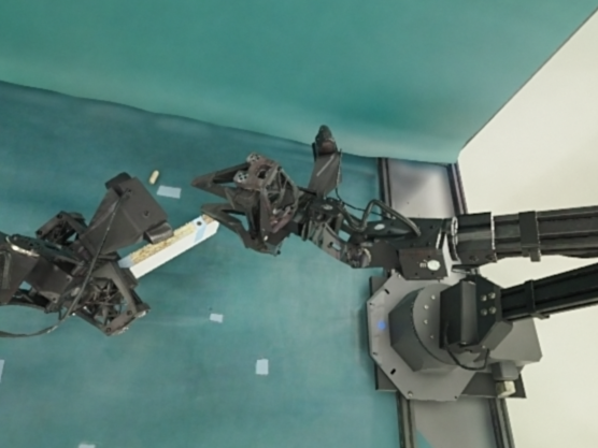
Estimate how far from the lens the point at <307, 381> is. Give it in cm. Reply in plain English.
The distance between the lens and the point at <307, 381> is 62.9 centimetres.
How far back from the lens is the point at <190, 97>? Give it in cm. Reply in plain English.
The point at <190, 97> has a depth from the camera of 77.2 centimetres.
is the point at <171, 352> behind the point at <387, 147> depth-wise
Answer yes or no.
no
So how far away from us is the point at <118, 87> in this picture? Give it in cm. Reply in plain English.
The distance between the lens and the point at <118, 87> is 74.9 centimetres.
